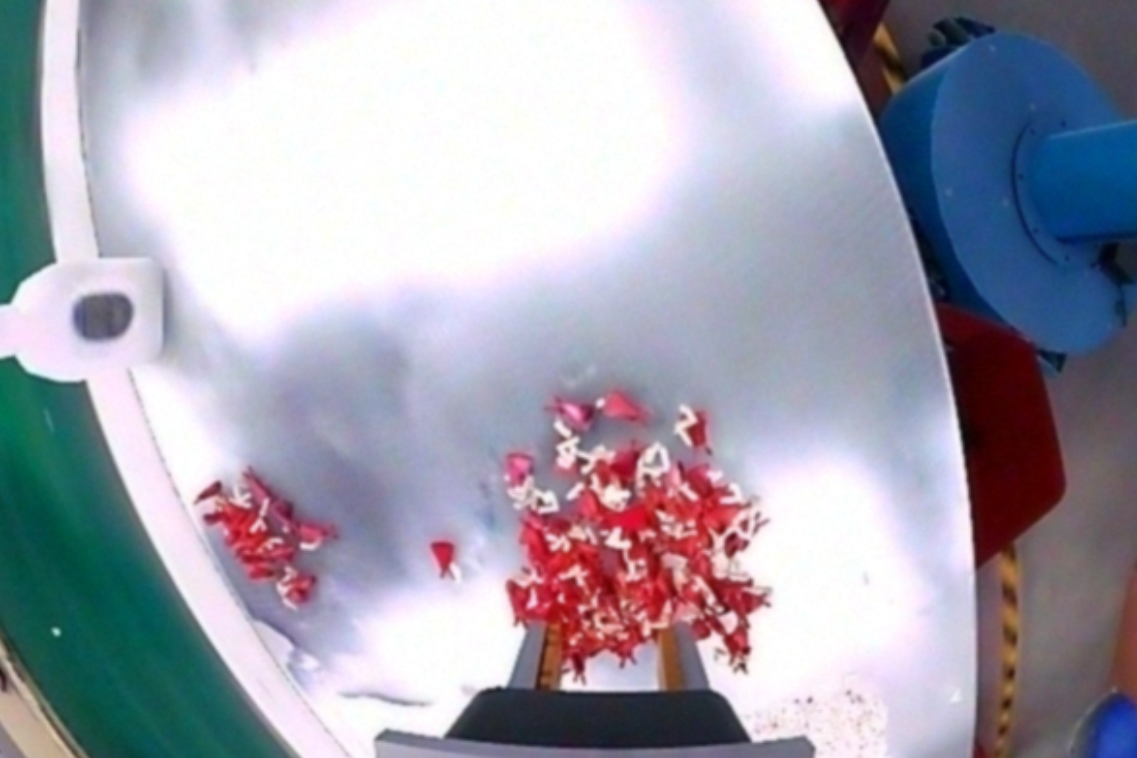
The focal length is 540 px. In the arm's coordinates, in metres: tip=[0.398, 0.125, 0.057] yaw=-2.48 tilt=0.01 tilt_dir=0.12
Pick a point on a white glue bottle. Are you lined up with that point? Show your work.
White glue bottle: pixel (64, 311)
Where the gripper would land: (612, 543)
Error right in the picture: about -0.178 m
Error up in the picture: about 0.084 m
Picture right, in the arm's axes = (cos(yaw), sin(yaw)) = (cos(-2.48), sin(-2.48)) = (-0.789, -0.614)
Picture up, in the arm's axes = (-sin(yaw), cos(yaw)) = (0.614, -0.789)
Move = error right * picture right + error up * picture up = -0.178 * (-0.789, -0.614) + 0.084 * (0.614, -0.789) = (0.192, 0.043) m
New position = tip + move = (0.398, 0.125) + (0.192, 0.043) = (0.590, 0.168) m
Length of the move = sqrt(0.192^2 + 0.043^2) = 0.197 m
Lined up (within 0.02 m)? 0.197 >= 0.02, so no
